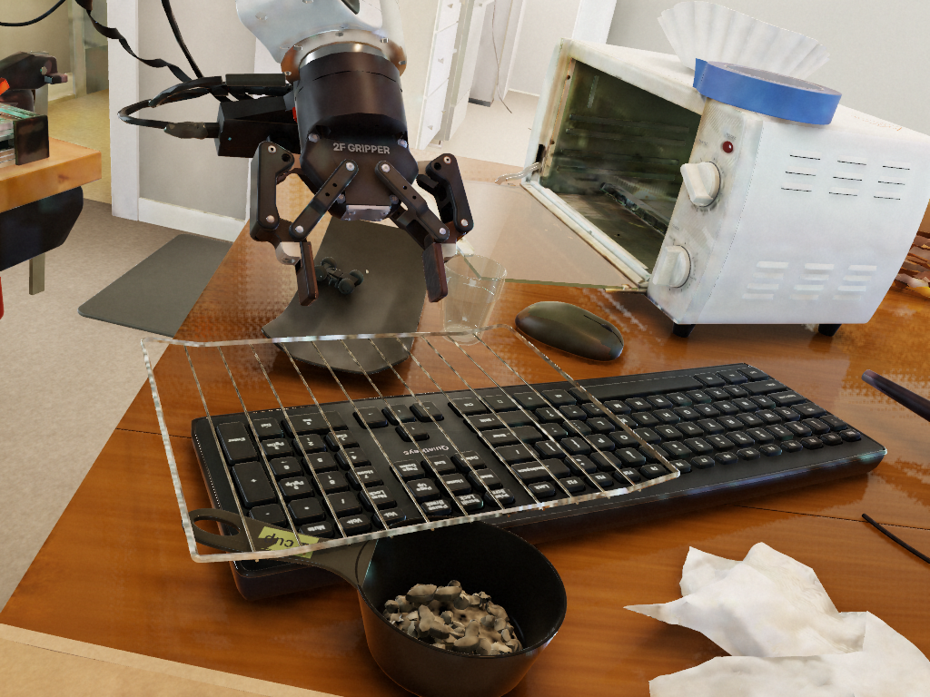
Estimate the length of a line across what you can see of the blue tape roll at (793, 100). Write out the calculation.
Real span ≈ 11.7 cm
Opposite edges: (694, 74), (835, 110)
Span in the image = sqrt((835 - 694)^2 + (110 - 74)^2) = 146 px
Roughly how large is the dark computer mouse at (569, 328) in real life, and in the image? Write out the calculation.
Real span ≈ 9.0 cm
Opposite edges: (520, 312), (623, 346)
Span in the image = sqrt((623 - 520)^2 + (346 - 312)^2) = 108 px
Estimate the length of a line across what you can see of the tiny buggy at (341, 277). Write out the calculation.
Real span ≈ 3.7 cm
Opposite edges: (316, 265), (357, 285)
Span in the image = sqrt((357 - 316)^2 + (285 - 265)^2) = 46 px
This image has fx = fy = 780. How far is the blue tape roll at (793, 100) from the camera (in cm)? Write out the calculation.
Distance from the camera = focal length * real span / span in the image = 780 * 11.7 / 146 = 62.5 cm
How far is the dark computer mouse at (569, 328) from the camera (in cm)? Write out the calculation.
Distance from the camera = focal length * real span / span in the image = 780 * 9.0 / 108 = 65.0 cm
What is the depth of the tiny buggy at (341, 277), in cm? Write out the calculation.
Distance from the camera = focal length * real span / span in the image = 780 * 3.7 / 46 = 62.7 cm
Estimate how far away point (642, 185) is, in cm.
100.1
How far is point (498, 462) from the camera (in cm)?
45.8
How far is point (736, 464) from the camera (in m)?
0.499
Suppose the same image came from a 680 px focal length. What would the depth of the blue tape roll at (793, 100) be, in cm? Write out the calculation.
Distance from the camera = focal length * real span / span in the image = 680 * 11.7 / 146 = 54.5 cm
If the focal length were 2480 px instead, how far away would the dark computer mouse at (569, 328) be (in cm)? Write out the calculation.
Distance from the camera = focal length * real span / span in the image = 2480 * 9.0 / 108 = 206.7 cm
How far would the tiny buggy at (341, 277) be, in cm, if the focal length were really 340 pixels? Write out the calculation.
Distance from the camera = focal length * real span / span in the image = 340 * 3.7 / 46 = 27.3 cm
